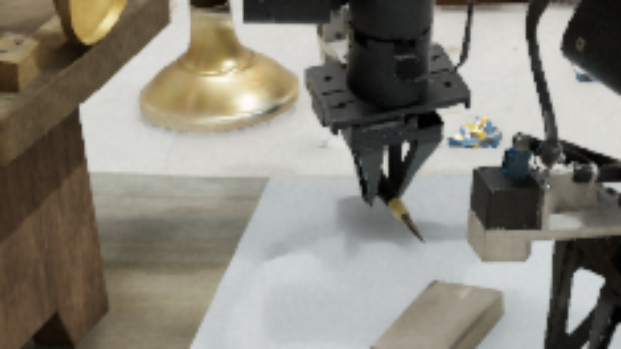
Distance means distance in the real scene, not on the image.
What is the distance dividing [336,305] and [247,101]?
32.5 centimetres

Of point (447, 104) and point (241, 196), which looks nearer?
point (447, 104)

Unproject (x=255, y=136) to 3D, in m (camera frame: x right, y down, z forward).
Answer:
(-0.042, -0.029, 2.028)

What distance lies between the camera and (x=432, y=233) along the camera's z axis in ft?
6.05

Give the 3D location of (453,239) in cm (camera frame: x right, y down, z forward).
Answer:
(9.8, 4.5, 183.5)

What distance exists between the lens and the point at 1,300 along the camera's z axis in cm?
163.3

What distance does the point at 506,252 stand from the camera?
1.44m

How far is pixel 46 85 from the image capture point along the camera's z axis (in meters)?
1.52

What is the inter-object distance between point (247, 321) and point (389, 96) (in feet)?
0.59

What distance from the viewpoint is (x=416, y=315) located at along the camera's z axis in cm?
169.7

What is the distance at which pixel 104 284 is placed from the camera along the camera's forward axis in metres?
1.76

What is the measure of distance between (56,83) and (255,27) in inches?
28.14

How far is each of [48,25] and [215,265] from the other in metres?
0.30

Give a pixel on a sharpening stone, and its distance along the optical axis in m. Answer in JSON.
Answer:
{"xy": [439, 331], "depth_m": 1.675}

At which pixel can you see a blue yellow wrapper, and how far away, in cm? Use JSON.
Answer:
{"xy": [474, 133], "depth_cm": 198.7}

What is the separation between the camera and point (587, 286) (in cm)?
175.2

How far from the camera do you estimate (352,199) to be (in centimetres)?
190.8
